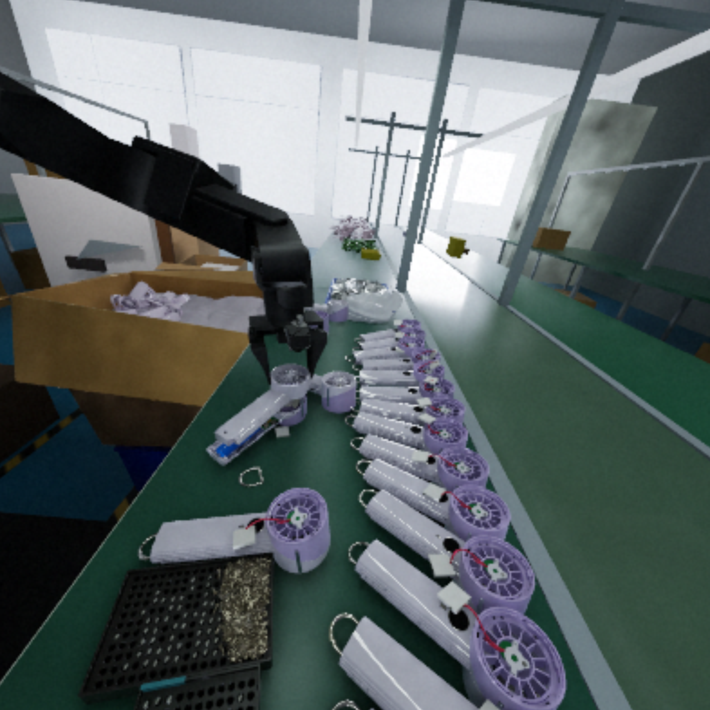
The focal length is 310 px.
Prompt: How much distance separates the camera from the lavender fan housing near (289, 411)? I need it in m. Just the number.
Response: 0.511

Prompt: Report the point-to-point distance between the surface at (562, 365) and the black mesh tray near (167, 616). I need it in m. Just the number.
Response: 0.996

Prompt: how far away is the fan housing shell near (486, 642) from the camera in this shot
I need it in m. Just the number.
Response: 0.239

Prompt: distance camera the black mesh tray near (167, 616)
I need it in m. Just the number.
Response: 0.247

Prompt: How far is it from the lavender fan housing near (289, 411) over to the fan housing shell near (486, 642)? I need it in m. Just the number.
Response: 0.373

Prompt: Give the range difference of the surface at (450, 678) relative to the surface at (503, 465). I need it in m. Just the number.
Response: -0.246

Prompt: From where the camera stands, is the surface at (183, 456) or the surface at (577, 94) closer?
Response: surface at (183, 456)

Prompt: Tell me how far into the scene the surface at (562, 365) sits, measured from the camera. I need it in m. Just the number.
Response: 0.884

